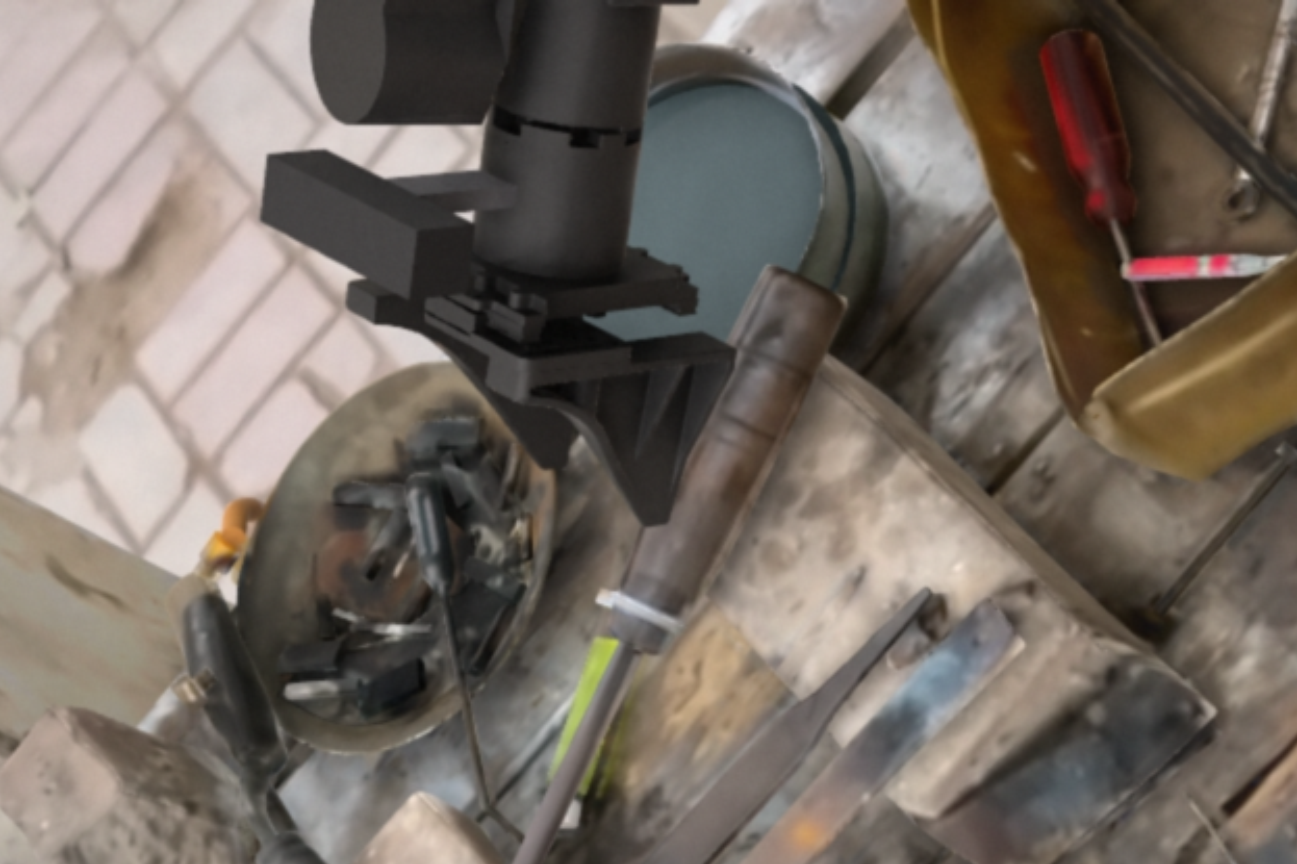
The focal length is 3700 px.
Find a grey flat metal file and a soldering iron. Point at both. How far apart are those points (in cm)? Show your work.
Grey flat metal file: pixel (779, 748), depth ≈ 139.5 cm
Soldering iron: pixel (663, 583), depth ≈ 142.6 cm
Difference in the image plane ≈ 7.4 cm
Depth difference = 142.6 - 139.5 = 3.1 cm
Straight-line distance = sqrt(difference in the image plane^2 + depth difference^2) = sqrt(7.4^2 + 3.1^2) = 8.0 cm
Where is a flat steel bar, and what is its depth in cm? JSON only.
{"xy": [898, 731], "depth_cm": 136.3}
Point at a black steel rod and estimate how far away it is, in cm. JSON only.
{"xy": [1264, 173], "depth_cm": 141.7}
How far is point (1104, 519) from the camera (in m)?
1.422
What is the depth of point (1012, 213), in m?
1.422
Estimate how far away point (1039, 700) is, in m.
1.344
